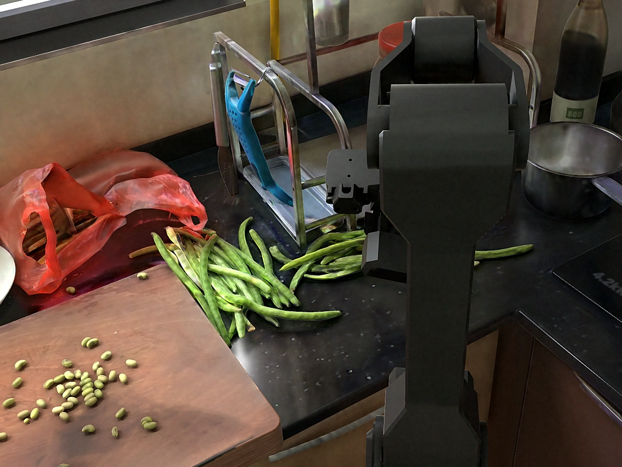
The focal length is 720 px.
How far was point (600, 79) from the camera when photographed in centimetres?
102.3

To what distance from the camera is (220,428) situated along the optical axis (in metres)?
0.665

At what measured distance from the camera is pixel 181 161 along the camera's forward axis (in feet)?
3.683

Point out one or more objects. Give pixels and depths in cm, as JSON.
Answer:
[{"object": "bean pod", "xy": [213, 281], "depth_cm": 85.2}, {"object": "blue peeler", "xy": [236, 103], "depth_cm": 83.9}, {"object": "dark bottle", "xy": [582, 22], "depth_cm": 97.4}, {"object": "red plastic bag", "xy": [103, 182], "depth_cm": 92.6}]

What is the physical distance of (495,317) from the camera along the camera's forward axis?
31.64 inches

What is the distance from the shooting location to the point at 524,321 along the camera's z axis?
806 mm

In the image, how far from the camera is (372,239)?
727 mm

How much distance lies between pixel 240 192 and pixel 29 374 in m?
0.406

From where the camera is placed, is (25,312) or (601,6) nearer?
(25,312)

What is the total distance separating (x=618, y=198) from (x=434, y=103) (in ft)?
1.781

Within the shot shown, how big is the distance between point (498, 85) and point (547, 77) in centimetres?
78.3

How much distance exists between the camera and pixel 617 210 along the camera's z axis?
0.945 metres

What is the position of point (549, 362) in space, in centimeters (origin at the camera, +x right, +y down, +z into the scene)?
(26.9, 14.6, 81.0)

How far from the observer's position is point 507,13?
3.486 ft

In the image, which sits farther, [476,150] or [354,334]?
[354,334]

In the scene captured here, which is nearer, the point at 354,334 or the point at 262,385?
the point at 262,385

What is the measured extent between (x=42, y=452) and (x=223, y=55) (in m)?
0.543

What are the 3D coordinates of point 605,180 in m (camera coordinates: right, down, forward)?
(0.356, -0.064, 0.868)
